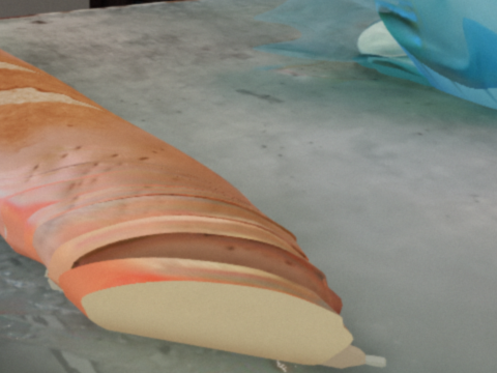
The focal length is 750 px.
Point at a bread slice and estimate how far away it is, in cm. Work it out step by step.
Pixel: (208, 313)
Opposite edges: (59, 277), (346, 328)
Apparent size = sqrt((346 - 59)**2 + (328 - 277)**2) = 291 px
Actual size ~ 13.5 cm
Distance = focal length * actual size / apparent size = 750 * 13.5 / 291 = 34.8 cm
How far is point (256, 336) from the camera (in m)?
0.346
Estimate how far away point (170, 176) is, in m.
0.383
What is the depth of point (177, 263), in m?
0.328
